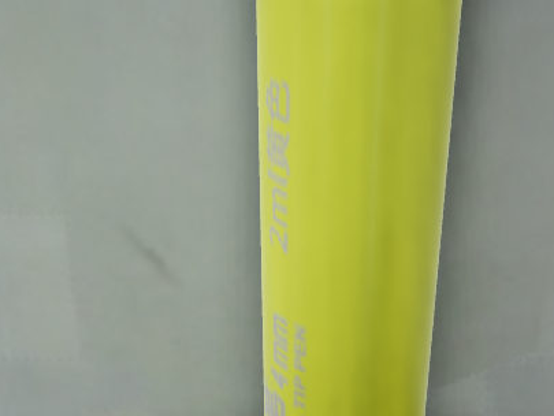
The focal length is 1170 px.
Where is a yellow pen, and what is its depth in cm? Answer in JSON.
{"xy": [370, 69], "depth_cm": 8.4}
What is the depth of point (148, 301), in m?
0.125
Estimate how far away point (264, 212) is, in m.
0.097
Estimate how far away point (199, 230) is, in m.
0.120
